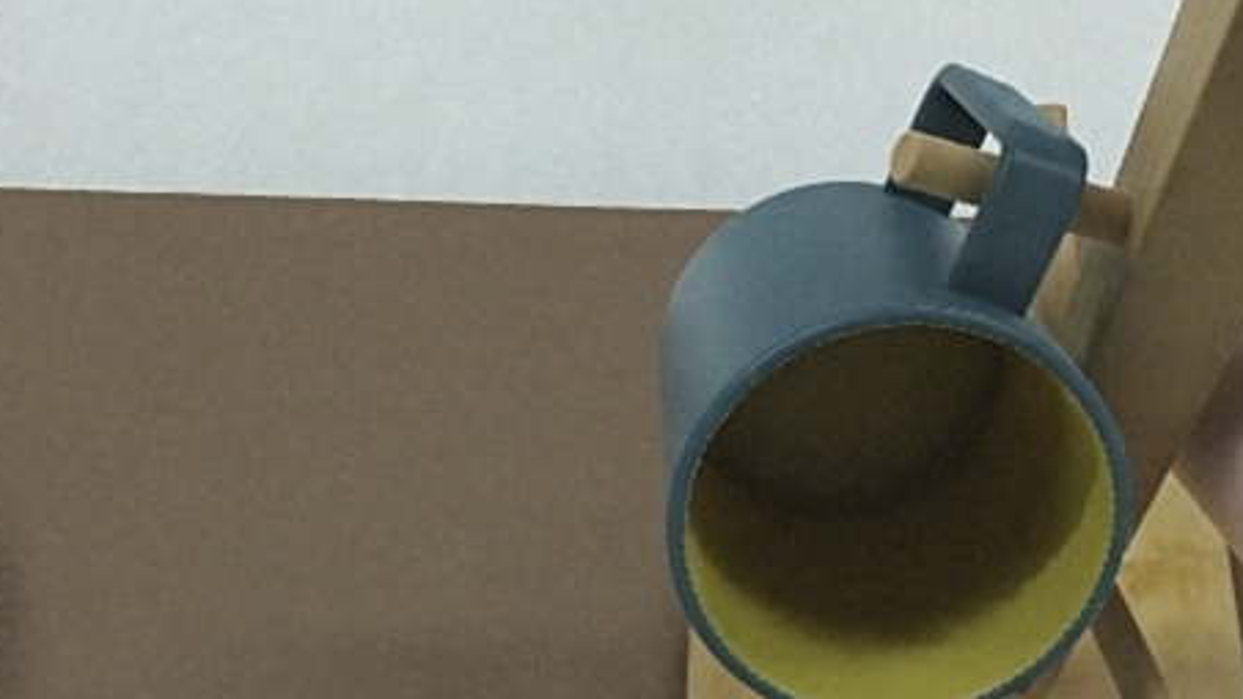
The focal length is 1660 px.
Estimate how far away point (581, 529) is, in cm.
51.3
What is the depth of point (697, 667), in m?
0.47
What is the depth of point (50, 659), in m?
0.49
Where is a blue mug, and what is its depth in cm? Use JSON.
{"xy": [928, 524], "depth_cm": 36.2}
